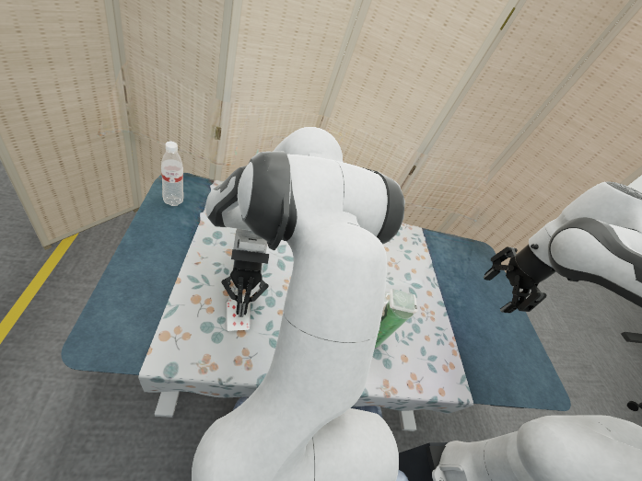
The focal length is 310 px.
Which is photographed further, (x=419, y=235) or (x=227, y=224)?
(x=419, y=235)

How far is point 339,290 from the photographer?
0.299 meters

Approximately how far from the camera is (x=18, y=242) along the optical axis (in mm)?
1549

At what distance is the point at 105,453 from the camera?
114.9 cm

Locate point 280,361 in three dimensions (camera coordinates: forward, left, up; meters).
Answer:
(0.336, 0.043, -0.130)

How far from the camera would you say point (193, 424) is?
1290 millimetres

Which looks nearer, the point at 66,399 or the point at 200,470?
the point at 200,470

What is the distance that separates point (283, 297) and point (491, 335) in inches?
29.42

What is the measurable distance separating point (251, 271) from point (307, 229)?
1.759ft

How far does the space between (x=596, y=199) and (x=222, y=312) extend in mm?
849

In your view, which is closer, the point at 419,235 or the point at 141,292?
the point at 141,292

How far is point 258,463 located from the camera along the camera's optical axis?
32.4 cm

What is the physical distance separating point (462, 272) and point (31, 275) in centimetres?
194.7

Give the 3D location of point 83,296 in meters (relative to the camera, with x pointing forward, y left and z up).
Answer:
(1.479, 1.125, -0.267)

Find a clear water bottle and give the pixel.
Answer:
(174, 164)

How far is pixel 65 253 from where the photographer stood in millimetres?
1587

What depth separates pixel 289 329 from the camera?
32.6 cm

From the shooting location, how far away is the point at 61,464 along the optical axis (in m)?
1.095
